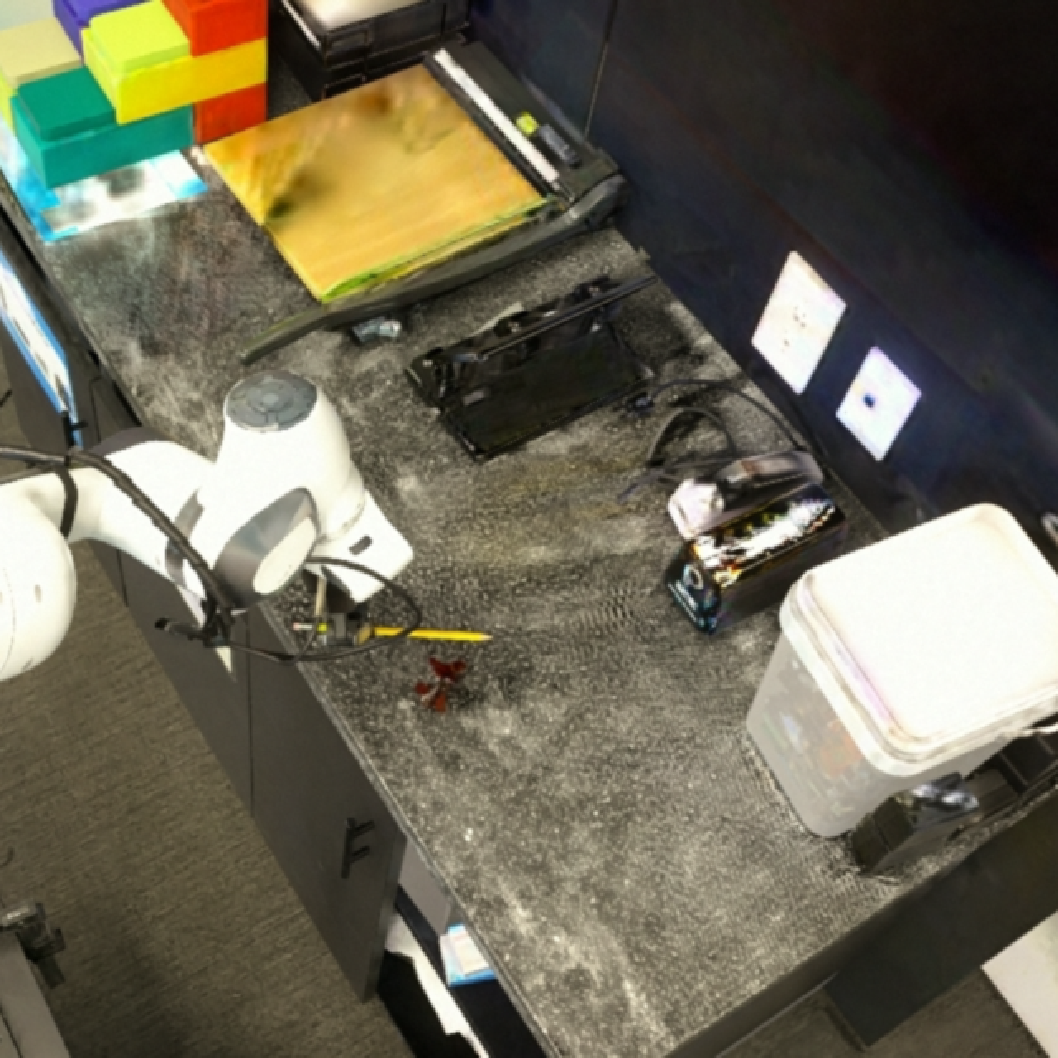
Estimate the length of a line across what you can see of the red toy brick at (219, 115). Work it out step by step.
Physical size ≈ 9.8 cm
Opposite edges: (193, 124), (266, 102)
Apparent size = √((266 − 193)² + (124 − 102)²) = 76 px
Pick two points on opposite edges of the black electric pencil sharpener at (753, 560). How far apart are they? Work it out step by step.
Physical size ≈ 19.1 cm
Opposite edges: (674, 600), (844, 515)
Apparent size = √((844 − 674)² + (600 − 515)²) = 190 px
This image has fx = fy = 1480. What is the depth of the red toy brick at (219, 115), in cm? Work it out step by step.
Distance = focal length × physical size / apparent size = 1480 × 9.8 / 76 = 190.8 cm
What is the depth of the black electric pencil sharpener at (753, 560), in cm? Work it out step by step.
Distance = focal length × physical size / apparent size = 1480 × 19.1 / 190 = 148.8 cm
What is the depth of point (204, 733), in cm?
222.3
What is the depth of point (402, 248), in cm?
171.1
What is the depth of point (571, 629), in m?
1.517
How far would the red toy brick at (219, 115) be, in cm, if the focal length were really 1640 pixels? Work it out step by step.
Distance = focal length × physical size / apparent size = 1640 × 9.8 / 76 = 211.5 cm
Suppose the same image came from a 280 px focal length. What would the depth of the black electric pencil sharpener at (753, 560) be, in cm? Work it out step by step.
Distance = focal length × physical size / apparent size = 280 × 19.1 / 190 = 28.1 cm
